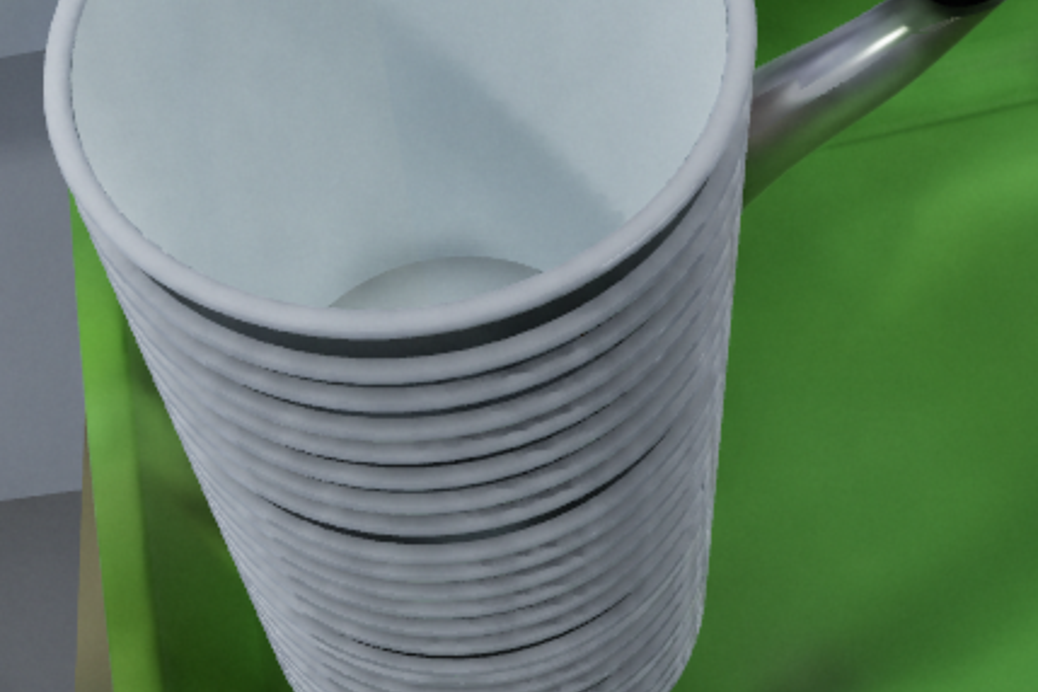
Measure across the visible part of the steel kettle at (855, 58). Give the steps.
Physical size ≈ 1.8 cm
Edge pixels: (834, 29), (887, 100)
Size in pixels = sqrt((887 - 834)^2 + (100 - 29)^2) = 89 px
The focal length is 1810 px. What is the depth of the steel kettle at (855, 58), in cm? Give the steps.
Depth = focal length * physical size / size in pixels = 1810 * 1.8 / 89 = 36.6 cm
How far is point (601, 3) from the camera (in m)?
0.21
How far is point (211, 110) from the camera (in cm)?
22.3
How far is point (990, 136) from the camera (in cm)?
43.9
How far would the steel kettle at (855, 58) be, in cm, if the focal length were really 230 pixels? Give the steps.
Depth = focal length * physical size / size in pixels = 230 * 1.8 / 89 = 4.7 cm
